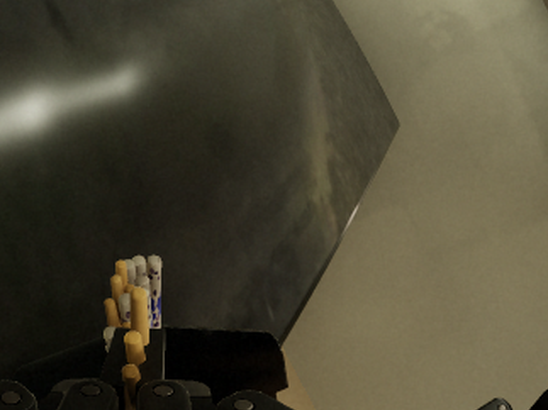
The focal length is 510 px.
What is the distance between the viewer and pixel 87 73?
46.3 cm

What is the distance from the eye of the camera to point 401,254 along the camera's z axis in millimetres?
1799

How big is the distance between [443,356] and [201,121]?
1.626m

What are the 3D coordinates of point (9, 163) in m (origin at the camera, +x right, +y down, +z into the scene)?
(-0.198, -0.034, 0.350)

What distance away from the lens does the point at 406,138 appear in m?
1.650

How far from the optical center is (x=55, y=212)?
0.372 m

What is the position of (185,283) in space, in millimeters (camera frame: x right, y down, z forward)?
(-83, 75, 474)

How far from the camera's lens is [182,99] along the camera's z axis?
0.589 meters

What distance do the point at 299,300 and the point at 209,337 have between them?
35.0 cm

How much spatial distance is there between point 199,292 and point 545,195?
1443 millimetres

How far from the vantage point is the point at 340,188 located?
36.19 inches

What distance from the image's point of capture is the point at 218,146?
2.019ft

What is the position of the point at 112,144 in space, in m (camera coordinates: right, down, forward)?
(-0.149, -0.057, 0.458)

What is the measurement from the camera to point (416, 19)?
1.500 m

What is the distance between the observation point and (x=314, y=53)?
1.124 m
